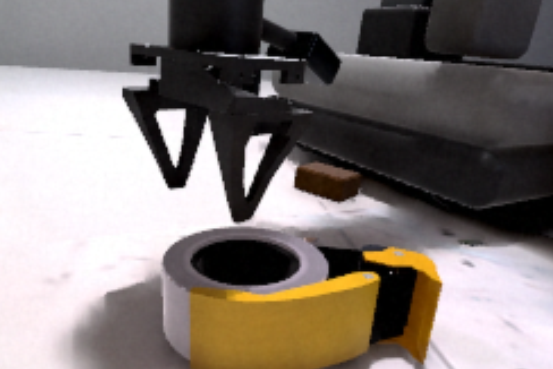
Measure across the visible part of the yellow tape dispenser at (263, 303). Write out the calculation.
Real size ~ 17.2 cm
Endpoints: (163, 303), (437, 303)
Size in pixels = 437 - 163 = 274 px
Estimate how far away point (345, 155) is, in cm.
63.5
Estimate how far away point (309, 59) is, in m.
0.297
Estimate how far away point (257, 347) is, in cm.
24.0
